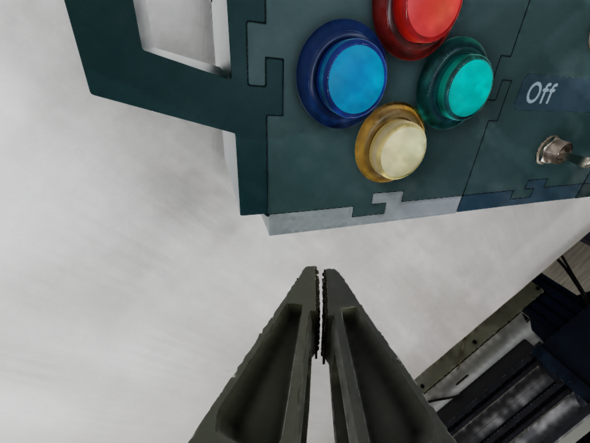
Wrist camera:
Query: Measure the spot at pixel (309, 25) to the spot at pixel (208, 72), straight line. Give it in cm.
Result: Roughly 3.4 centimetres.
Query: Is the spot at pixel (453, 245) or the spot at pixel (208, 72) the nearer one?
Result: The closer one is the spot at pixel (208, 72).
Query: depth of the spot at pixel (213, 293)
Give it in cm.
Result: The camera is 24.2 centimetres from the spot at pixel (213, 293).
